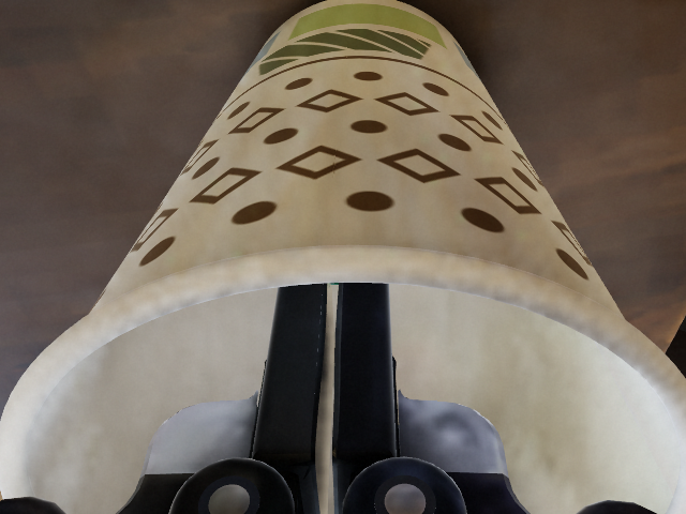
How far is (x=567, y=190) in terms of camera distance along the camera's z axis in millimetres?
189

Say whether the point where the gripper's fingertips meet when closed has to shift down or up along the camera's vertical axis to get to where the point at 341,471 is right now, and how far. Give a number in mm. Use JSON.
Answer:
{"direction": "down", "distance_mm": 17}

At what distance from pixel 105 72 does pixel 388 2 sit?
7.2 cm

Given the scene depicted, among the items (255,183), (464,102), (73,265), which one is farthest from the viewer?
(73,265)

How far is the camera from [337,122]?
92 mm

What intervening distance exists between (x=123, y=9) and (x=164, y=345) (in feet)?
0.28

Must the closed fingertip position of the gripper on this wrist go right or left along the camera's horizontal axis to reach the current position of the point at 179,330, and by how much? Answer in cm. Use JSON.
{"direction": "left", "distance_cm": 3.0}

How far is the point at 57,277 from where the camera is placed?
0.710 feet

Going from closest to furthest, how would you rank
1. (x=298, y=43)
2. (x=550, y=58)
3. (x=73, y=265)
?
(x=298, y=43) → (x=550, y=58) → (x=73, y=265)

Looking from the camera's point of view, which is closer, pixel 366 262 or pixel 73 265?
pixel 366 262

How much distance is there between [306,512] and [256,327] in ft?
0.25

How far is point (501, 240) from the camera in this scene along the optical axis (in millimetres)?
72

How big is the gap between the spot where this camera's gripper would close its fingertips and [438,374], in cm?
4.9

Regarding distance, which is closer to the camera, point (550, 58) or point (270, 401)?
point (270, 401)

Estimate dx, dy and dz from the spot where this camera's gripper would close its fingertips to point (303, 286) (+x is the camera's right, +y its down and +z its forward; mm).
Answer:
(-4, -2, -15)

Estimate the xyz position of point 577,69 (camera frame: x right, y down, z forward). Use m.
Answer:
(0.057, -0.046, 0.167)

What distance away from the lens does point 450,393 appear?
144 millimetres

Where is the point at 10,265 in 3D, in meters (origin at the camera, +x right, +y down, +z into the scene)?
(-0.102, 0.002, 0.214)

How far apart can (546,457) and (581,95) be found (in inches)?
3.75

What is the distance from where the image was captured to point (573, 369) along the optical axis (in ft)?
0.38

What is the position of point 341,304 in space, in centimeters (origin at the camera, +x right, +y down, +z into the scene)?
(0.0, 0.6, 9.0)

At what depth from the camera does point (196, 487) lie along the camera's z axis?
67 mm

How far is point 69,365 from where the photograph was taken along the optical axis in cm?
7.0

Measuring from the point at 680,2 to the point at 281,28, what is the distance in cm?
9.2

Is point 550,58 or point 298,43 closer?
point 298,43

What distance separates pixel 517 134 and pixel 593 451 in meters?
0.10

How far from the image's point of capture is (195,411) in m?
0.08
